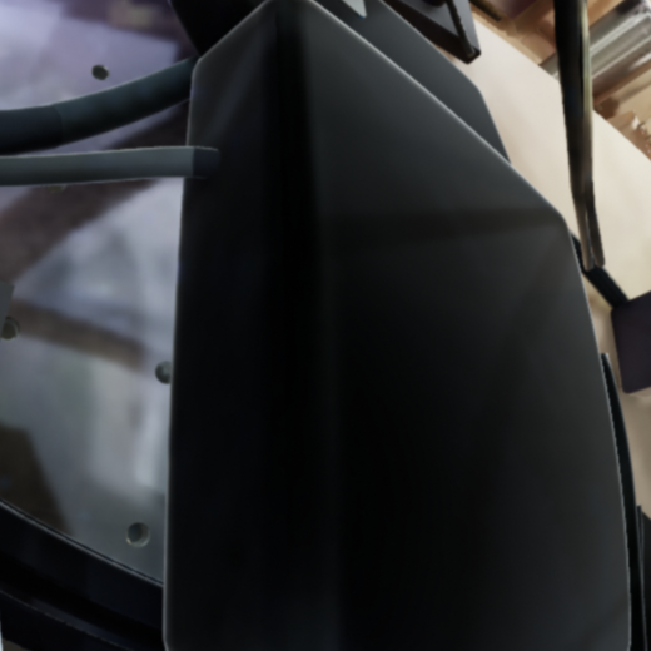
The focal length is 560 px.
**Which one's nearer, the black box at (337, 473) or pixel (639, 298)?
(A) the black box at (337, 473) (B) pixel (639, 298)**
A

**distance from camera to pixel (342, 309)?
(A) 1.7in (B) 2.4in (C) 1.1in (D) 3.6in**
D

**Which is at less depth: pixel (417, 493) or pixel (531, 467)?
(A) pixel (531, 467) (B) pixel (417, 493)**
B

